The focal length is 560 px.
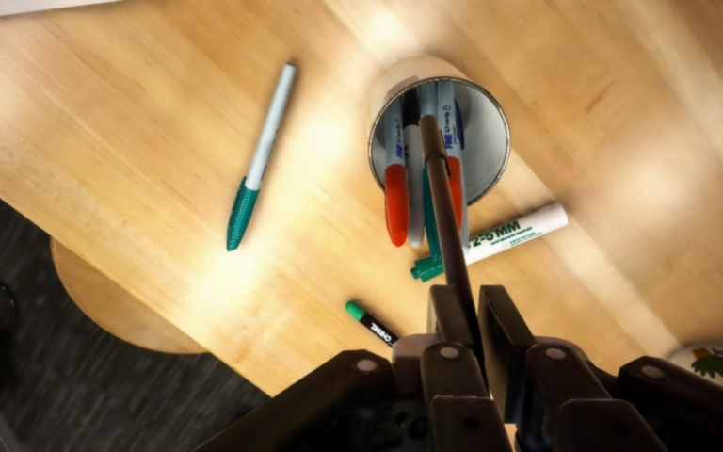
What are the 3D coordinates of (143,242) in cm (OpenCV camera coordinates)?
(-16.2, 1.2, 41.3)

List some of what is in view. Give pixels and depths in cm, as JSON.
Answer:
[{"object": "white green pen", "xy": [267, 128], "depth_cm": 37.0}, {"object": "white orange-red pen", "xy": [394, 142], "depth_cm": 31.2}, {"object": "green marker", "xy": [374, 328], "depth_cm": 43.9}]

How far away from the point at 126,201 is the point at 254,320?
134 mm

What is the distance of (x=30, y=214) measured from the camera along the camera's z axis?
0.401 meters

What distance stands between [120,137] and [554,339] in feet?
1.096

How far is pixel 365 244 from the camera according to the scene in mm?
420

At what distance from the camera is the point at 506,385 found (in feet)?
0.432

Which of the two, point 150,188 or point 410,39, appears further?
point 150,188

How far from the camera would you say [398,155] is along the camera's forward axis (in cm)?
30.3

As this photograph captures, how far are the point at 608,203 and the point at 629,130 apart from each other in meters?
0.056

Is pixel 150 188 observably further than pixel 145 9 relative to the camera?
Yes

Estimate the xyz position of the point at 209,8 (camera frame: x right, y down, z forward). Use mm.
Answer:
(-95, -136, 347)

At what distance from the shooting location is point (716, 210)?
418 mm

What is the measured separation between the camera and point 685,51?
368 mm

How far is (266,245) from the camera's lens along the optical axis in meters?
0.417

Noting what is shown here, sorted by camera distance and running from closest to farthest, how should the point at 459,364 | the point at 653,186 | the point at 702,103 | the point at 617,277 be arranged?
the point at 459,364
the point at 702,103
the point at 653,186
the point at 617,277

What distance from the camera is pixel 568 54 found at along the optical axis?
36.6 centimetres

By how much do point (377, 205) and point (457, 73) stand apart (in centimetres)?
13.5
